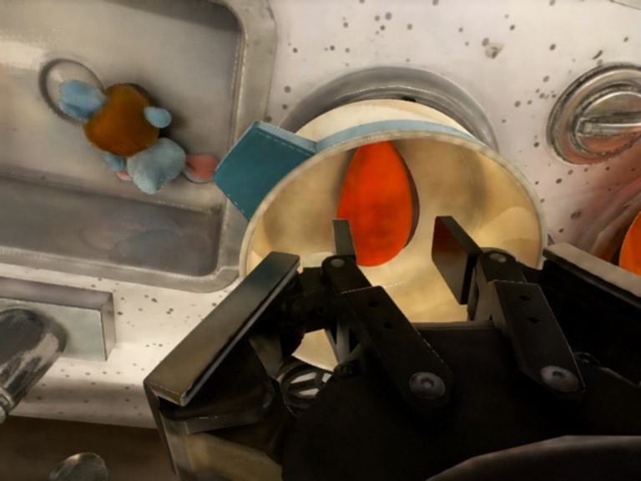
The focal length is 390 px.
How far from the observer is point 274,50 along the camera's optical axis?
0.18m

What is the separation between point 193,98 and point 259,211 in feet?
0.51

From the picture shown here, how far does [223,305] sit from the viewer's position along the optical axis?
9.8 cm

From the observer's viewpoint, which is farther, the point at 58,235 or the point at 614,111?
the point at 58,235

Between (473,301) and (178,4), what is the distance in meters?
0.23

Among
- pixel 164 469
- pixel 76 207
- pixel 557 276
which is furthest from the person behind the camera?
pixel 164 469

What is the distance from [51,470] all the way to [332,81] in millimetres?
360

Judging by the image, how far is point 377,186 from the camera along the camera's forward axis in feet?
0.59

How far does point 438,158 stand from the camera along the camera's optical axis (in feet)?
0.63

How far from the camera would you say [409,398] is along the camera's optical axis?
0.07 m

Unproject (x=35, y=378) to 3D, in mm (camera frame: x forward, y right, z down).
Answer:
(228, -168, 82)

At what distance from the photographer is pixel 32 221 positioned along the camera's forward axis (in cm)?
25.5

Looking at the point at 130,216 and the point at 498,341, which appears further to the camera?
the point at 130,216

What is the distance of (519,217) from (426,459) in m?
0.13

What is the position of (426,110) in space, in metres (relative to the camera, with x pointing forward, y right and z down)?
(0.159, 0.044, -0.053)

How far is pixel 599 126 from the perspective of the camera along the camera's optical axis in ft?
0.62

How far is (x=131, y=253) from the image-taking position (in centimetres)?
25.6
